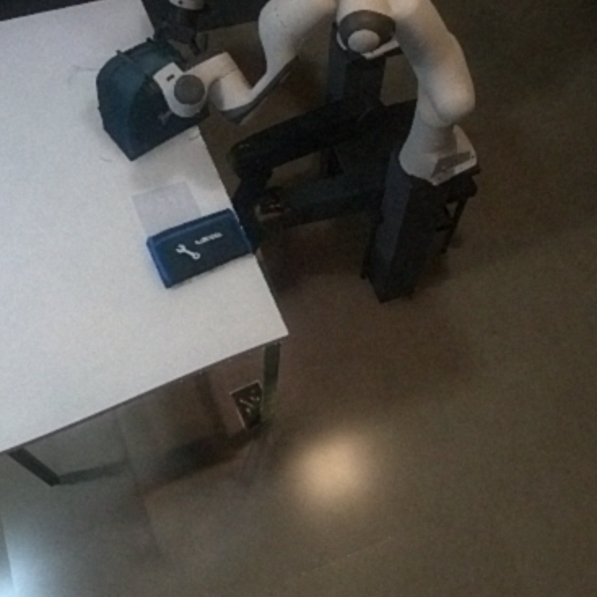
Quick one: depth of pixel [591, 173] (meters)?

3.02 metres

Are the camera and pixel [389, 83] separated by more than 2.5 metres? Write 1 for yes and 0 for no.

1

Is pixel [404, 228] farther from the camera than pixel [506, 152]? Write 1 for yes and 0 for no.

0

What's the camera depth reading for pixel [430, 204] (meters)?

2.18 metres

Give the depth of pixel [321, 575] relative to the camera. Answer in meters.

2.29 metres

How far back from the lens is pixel [300, 212] (meters)?

2.28 metres

